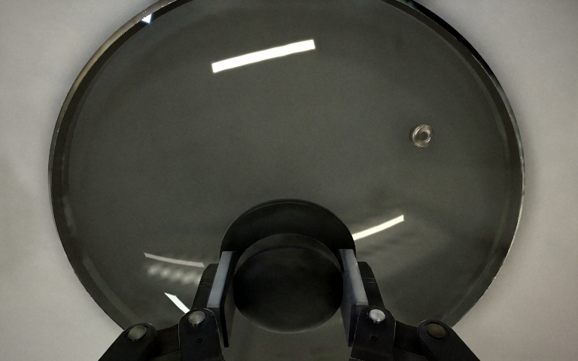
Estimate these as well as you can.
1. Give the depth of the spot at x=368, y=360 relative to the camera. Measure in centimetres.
About 11 cm from the camera.
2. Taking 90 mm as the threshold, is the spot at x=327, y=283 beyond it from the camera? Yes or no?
Yes
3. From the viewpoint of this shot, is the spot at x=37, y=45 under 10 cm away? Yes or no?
No
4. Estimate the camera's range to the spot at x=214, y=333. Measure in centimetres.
Maybe 12 cm.
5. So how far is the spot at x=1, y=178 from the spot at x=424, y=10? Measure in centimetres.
I get 23 cm.
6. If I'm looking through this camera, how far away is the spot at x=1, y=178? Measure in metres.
0.19 m from the camera.
